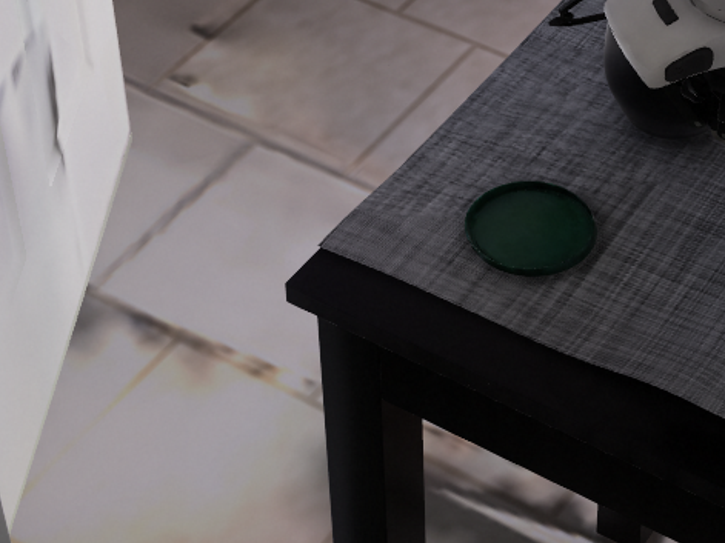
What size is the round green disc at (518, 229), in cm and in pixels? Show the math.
True size ≈ 8.9 cm
Endpoints: (464, 229), (596, 229)
Size in pixels = 596 - 464 = 132 px
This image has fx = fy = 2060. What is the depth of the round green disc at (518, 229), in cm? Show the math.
Depth = focal length × true size / size in pixels = 2060 × 8.9 / 132 = 138.9 cm
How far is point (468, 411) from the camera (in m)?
1.354
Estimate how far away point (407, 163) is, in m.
1.445
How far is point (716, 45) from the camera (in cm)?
120.7
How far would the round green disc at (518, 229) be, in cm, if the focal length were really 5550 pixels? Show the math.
Depth = focal length × true size / size in pixels = 5550 × 8.9 / 132 = 374.2 cm
